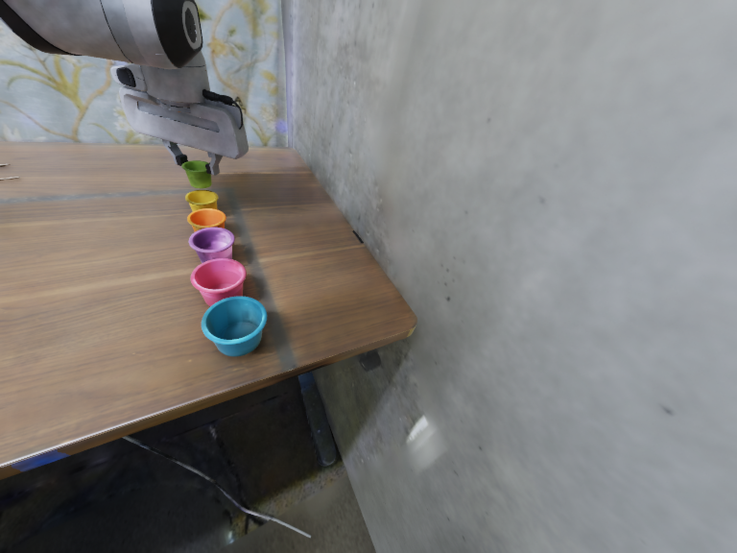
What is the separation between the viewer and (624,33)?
197 mm

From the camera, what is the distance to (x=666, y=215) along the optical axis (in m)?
0.194

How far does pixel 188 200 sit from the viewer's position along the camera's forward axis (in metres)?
0.521

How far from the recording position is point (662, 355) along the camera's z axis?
208mm

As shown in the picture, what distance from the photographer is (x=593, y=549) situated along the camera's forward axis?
0.279 m

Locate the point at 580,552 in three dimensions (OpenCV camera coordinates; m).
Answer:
(0.221, 0.288, 0.292)

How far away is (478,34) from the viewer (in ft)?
0.955

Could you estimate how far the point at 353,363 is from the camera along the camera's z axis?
77.1 cm

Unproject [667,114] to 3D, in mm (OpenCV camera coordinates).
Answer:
(199, -107, 186)

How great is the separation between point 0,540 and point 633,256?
151.8 cm

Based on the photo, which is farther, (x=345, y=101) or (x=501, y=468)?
(x=345, y=101)

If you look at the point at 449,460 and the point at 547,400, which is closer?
the point at 547,400

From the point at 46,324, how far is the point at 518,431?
59.1cm

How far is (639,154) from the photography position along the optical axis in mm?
200

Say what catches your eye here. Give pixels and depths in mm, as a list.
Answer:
- green stacking cup (194, 178): 521 mm
- pink stacking cup (215, 283): 434 mm

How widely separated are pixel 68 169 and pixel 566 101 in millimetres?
870

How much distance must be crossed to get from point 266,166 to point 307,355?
59.6cm

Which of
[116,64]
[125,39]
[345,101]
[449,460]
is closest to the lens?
[125,39]
